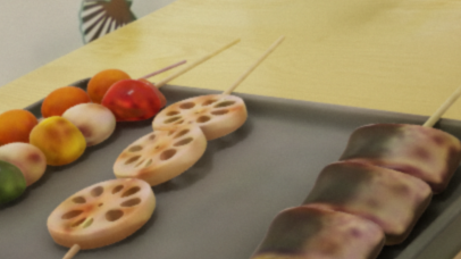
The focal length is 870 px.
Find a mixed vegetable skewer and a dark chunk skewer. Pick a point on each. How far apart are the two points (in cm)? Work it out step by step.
Mixed vegetable skewer: at (135, 94), depth ≈ 55.3 cm
Dark chunk skewer: at (366, 199), depth ≈ 36.6 cm
Offset across the image ≈ 12.3 cm
Depth offset = 55.3 - 36.6 = 18.7 cm
Total distance = √(offset across the image² + depth offset²) = √(12.3² + 18.7²) = 22.4 cm
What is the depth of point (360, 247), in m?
0.341
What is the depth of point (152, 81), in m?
0.846
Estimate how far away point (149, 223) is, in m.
0.430
